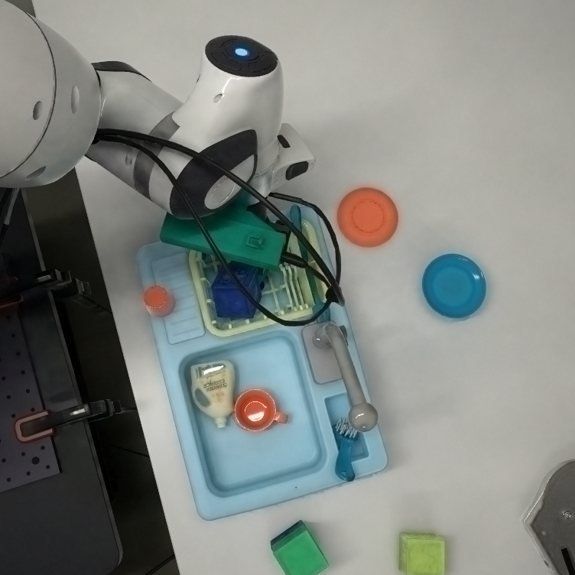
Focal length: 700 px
How far off is the yellow-green block at (x=415, y=563) from whoever took this picture?
Answer:
0.974 m
I'd like the distance from the camera to the green block at (x=297, y=557).
Answer:
0.916 m
Estimate the camera's range to the spot at pixel (x=135, y=273).
Answer:
1.077 m
From this vantage point, how far off is the orange plate at (x=365, y=225)?
Answer:
1.099 m
If I'm looking through this camera, how far away is the orange mug at (x=261, y=416)?
Answer:
1.012 m
